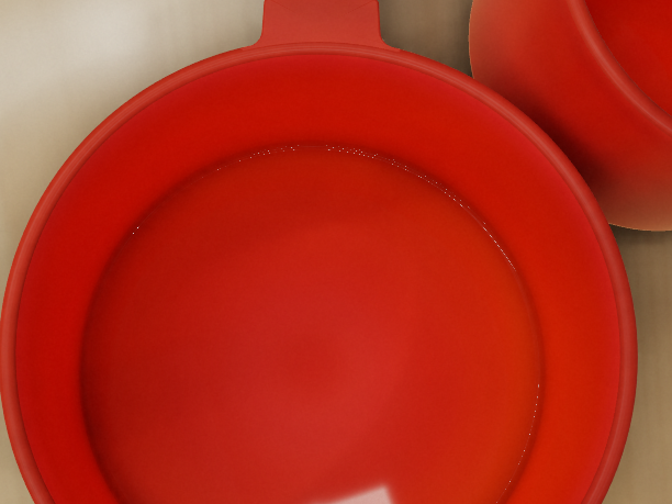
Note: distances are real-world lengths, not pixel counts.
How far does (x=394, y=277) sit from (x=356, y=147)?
0.79 inches

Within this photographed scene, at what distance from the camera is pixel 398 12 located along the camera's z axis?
164 mm

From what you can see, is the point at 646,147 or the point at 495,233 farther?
the point at 495,233

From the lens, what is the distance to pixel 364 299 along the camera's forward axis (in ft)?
0.519

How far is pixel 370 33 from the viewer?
13.1 centimetres

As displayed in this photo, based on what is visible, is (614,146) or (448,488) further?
(448,488)

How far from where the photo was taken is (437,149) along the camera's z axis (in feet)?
0.497

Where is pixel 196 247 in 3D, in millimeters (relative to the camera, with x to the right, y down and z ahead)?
(-20, -1, 158)

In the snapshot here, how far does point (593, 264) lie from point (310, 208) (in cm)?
4.6

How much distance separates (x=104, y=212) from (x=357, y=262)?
38mm

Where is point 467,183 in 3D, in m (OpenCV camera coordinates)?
(0.018, -0.010, 0.155)

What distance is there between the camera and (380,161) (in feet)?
0.532

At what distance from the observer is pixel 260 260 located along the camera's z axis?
0.159 meters

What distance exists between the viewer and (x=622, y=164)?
0.130 m

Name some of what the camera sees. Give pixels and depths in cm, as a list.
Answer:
- red measuring cup [383,373]: 15.6 cm

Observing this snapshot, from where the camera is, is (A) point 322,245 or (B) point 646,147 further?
(A) point 322,245

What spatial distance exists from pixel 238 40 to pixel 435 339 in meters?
0.053

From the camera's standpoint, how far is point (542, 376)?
15.6cm
